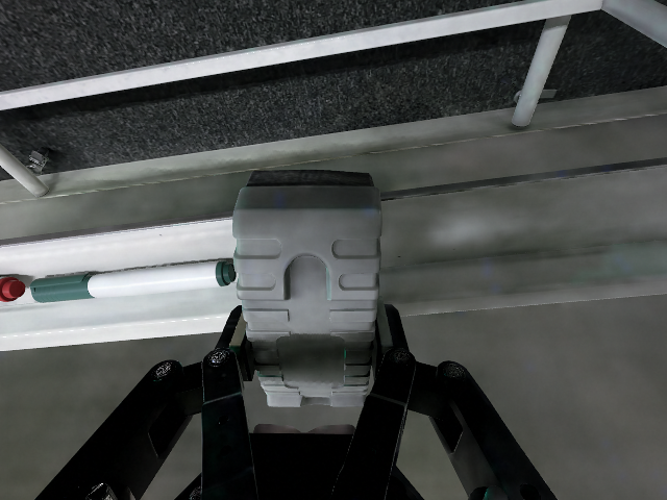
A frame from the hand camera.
- am i right that the spot at (x=351, y=461) is further from camera than the grey whiteboard eraser at (x=322, y=222)
[1] No
[2] Yes
- [1]
- the spot at (x=399, y=231) or the spot at (x=51, y=147) nearer to camera
[1] the spot at (x=51, y=147)
[2] the spot at (x=399, y=231)
- [2]
- Which is closer to the camera if you compare the spot at (x=514, y=172) and the spot at (x=16, y=198)?
[1] the spot at (x=16, y=198)
[2] the spot at (x=514, y=172)
- [2]
- Not the pixel distance, the real one: how far is the grey whiteboard eraser at (x=322, y=222) from the spot at (x=16, y=198)?
[1] 1.662 m
[2] 1.183 m
- [2]
- Estimate depth: the spot at (x=537, y=483).
[1] 0.026 m
[2] 0.084 m
[3] 0.047 m
- [2]
- What depth does the camera see the spot at (x=666, y=469) at?
[1] 0.050 m
[2] 0.188 m
[3] 0.097 m
[4] 0.364 m
- [4]
- Any idea how far the spot at (x=514, y=172) is from the spot at (x=351, y=461)?
[1] 0.749 m
[2] 1.450 m
[3] 0.387 m
[4] 0.200 m
- [1]
- I want to know how far the spot at (x=537, y=483) is from the spot at (x=51, y=147).
[1] 1.828 m
[2] 1.201 m
[3] 0.518 m
[4] 0.789 m
- [2]
